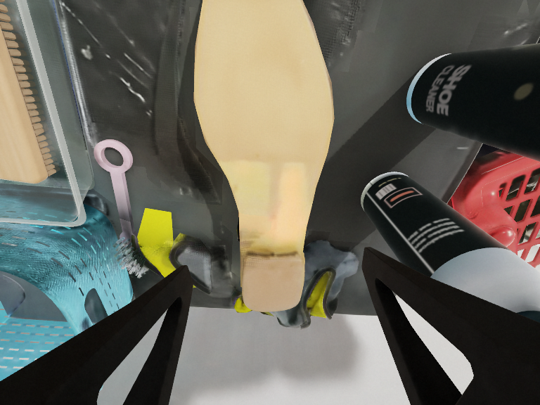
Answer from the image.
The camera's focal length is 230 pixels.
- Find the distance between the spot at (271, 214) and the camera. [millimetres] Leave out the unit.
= 182
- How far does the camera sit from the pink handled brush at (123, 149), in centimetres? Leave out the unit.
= 19.9
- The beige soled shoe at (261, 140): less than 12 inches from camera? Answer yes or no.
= yes
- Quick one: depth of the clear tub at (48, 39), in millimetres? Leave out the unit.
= 145
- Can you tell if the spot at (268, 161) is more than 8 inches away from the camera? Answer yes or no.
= no
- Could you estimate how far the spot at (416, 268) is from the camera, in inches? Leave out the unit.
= 5.6
